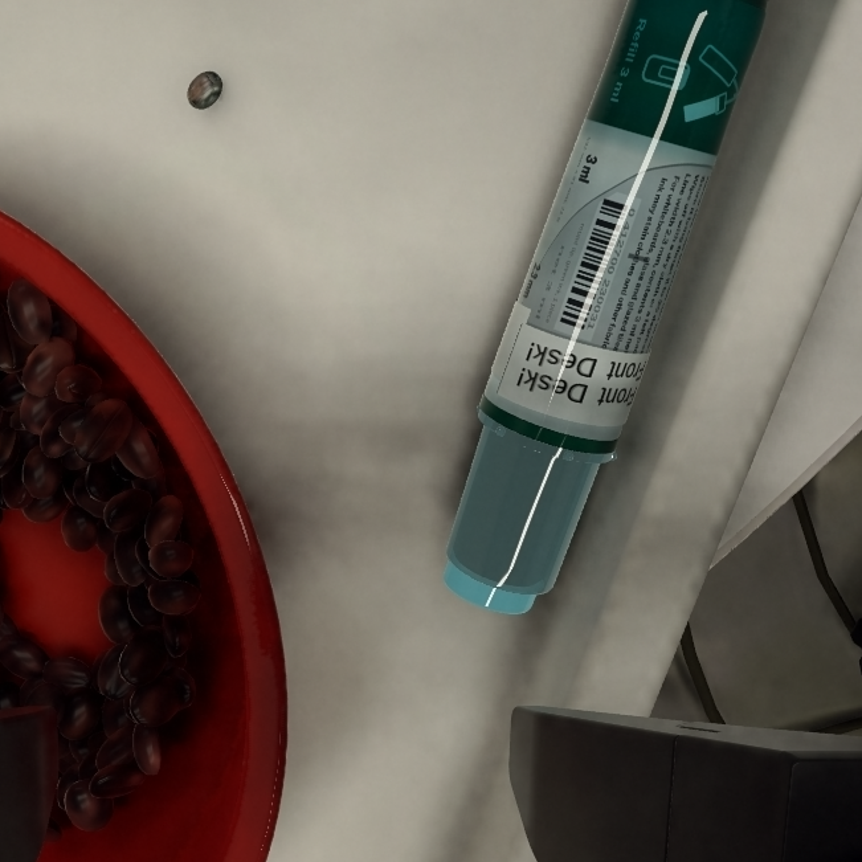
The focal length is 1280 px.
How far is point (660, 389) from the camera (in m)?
0.199
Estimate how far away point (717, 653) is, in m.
0.949
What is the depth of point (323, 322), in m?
0.231
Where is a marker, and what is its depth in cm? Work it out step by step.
Position in the image: (584, 310)
Opposite edges: (528, 271), (661, 316)
Size in the image = sqrt((661 - 528)^2 + (316 - 271)^2) = 140 px
True size: about 2.1 cm
Depth = focal length * true size / size in the image = 1280 * 2.1 / 140 = 19.2 cm
